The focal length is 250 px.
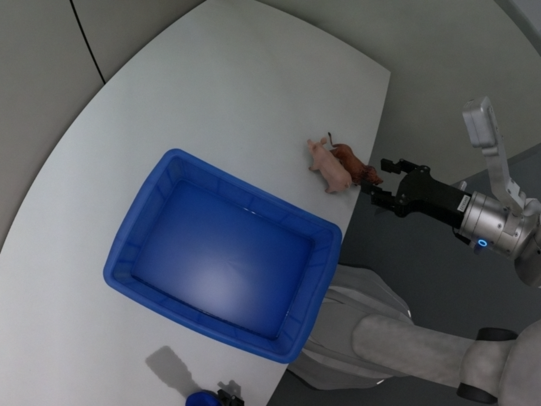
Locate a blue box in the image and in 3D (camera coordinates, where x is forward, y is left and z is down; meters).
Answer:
[200, 238], at (0.328, 0.095, 0.048)

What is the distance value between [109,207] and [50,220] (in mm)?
112

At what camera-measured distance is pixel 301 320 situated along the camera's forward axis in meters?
0.268

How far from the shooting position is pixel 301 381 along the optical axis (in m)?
0.938

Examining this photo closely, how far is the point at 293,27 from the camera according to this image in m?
0.496

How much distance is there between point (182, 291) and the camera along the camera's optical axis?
0.998ft

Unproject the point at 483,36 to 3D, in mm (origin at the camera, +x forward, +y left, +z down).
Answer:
(303, -452, -353)

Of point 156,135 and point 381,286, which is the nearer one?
point 156,135

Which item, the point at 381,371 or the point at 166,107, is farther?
the point at 381,371

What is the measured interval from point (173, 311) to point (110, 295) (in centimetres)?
12.7

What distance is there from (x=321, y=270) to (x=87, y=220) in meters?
0.335

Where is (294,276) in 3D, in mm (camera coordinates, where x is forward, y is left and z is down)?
(342, -34, 105)

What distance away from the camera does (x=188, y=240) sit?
1.063 feet

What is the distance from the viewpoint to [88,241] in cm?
29.1

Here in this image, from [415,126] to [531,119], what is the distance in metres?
0.366

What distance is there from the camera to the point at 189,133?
14.48 inches

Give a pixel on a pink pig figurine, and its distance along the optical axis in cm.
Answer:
[326,159], 35.4 cm

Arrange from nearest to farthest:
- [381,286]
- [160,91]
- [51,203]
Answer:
[51,203] → [160,91] → [381,286]

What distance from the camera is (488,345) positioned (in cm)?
28.9
